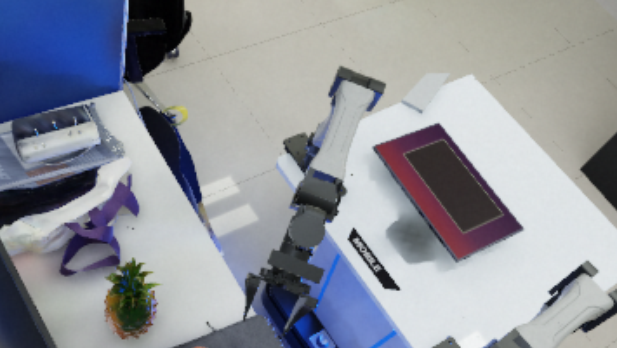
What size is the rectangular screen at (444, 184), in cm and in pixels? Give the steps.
True span ~ 35.3 cm
Opposite edges: (406, 134), (491, 246)
Span in the image = sqrt((491 - 406)**2 + (246 - 134)**2) = 141 px
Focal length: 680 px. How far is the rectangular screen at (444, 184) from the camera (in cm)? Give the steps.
Distance from the camera = focal length * true span / span in the image = 680 * 35.3 / 141 = 170.2 cm
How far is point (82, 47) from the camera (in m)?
1.51
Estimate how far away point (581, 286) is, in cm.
107.3
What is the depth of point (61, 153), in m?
1.48
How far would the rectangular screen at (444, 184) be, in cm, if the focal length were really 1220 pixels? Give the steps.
Distance from the camera = focal length * true span / span in the image = 1220 * 35.3 / 141 = 305.4 cm
